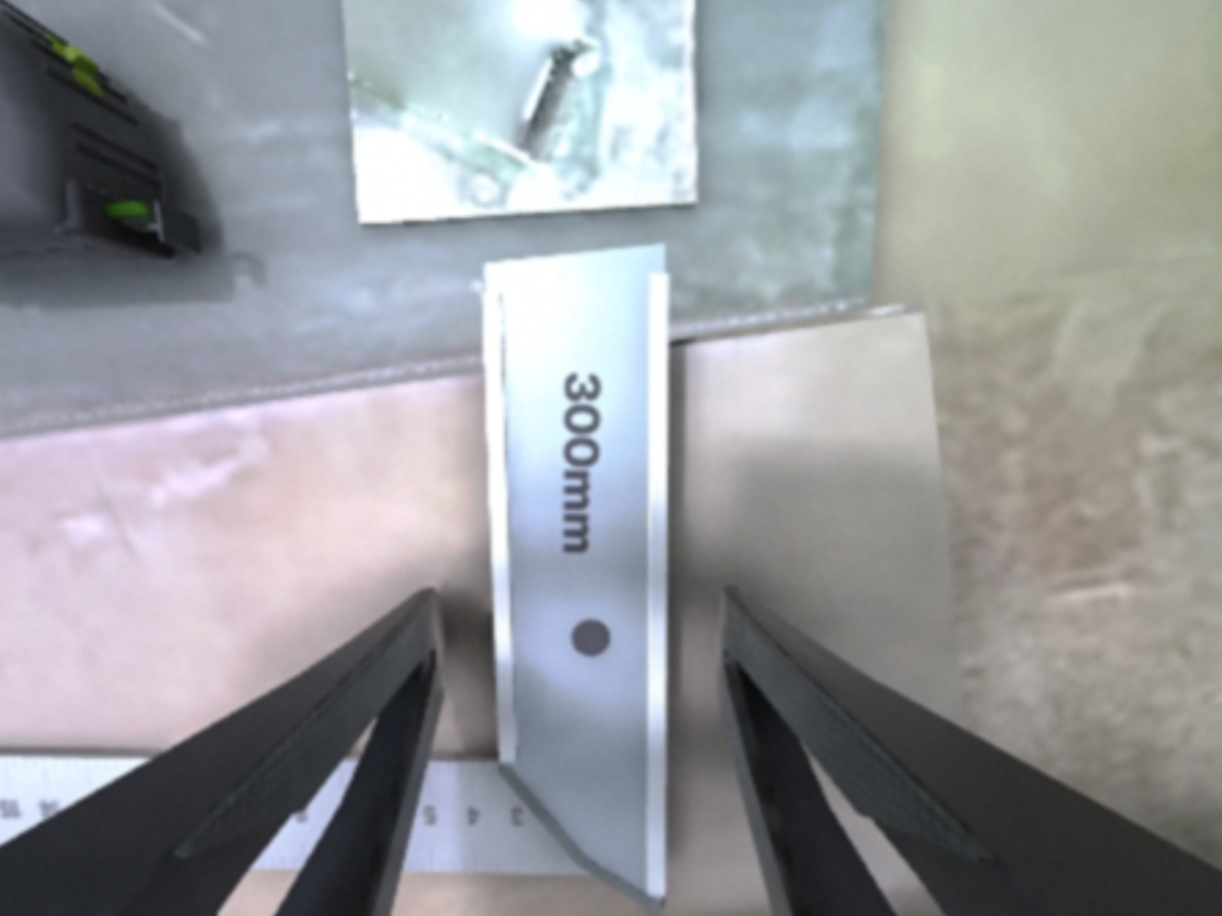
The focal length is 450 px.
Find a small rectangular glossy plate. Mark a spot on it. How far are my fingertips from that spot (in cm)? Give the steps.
Where the fingertips would meet: at (575, 616), depth ≈ 9.6 cm
Small rectangular glossy plate: at (536, 122), depth ≈ 13.2 cm
Ahead = object depth − fingertip depth = 13.2 − 9.6 = 3.6 cm
Right of the fingertips ≈ -1.1 cm
Down from the fingertips ≈ -13.0 cm
Straight-line distance = √(ahead² + right² + down²) = √(3.6² + (-1.1)² + (-13.0)²) = 13.5 cm
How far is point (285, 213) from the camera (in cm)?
14.0
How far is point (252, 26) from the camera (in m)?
0.134
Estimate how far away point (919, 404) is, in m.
0.096
